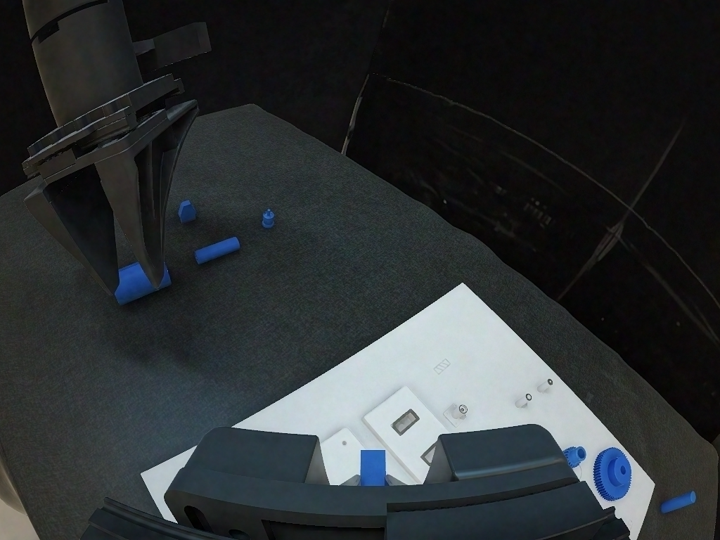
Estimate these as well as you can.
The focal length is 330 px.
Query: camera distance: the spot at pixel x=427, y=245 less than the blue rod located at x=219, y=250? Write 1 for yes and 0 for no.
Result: 0
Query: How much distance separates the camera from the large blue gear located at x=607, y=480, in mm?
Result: 223 mm from the camera.
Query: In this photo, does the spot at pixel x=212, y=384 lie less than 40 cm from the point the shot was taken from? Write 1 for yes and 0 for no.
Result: 1
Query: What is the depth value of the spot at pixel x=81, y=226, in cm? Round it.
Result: It's 14 cm away.
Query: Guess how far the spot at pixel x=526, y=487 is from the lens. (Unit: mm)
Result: Approximately 33 mm.
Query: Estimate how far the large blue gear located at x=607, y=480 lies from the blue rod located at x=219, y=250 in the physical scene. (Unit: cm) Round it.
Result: ~48 cm
